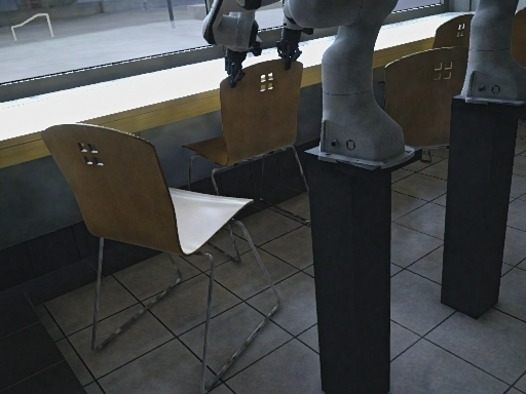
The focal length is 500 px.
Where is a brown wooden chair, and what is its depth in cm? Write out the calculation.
Position in the image: (265, 133)
Edge pixels: (184, 147), (294, 142)
Size in the image = √((294 - 184)² + (147 - 142)²) = 110 px
Actual size ≈ 51.4 cm
Distance = focal length × actual size / size in the image = 500 × 51.4 / 110 = 233.6 cm
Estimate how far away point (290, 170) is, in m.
3.06
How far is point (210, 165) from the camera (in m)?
2.69
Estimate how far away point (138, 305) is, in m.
1.98
